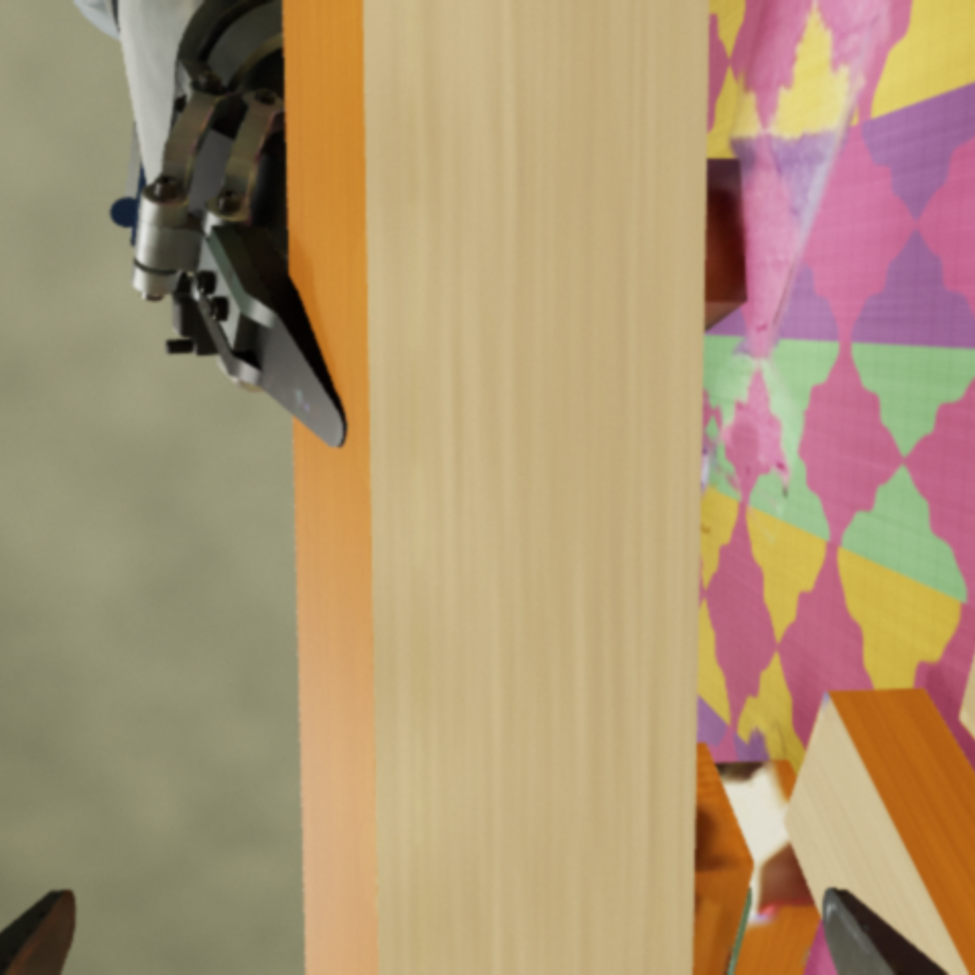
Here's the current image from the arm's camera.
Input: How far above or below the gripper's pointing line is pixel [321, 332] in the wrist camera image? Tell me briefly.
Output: 6.2 cm up in the wrist view.
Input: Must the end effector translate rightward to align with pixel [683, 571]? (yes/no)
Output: yes
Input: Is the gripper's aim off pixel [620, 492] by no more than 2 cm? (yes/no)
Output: no
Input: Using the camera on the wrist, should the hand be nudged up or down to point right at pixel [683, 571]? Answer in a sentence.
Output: It has to go up to point at pixel [683, 571].
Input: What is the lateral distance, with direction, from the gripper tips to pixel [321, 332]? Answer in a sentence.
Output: That's 2.5 cm to the left.
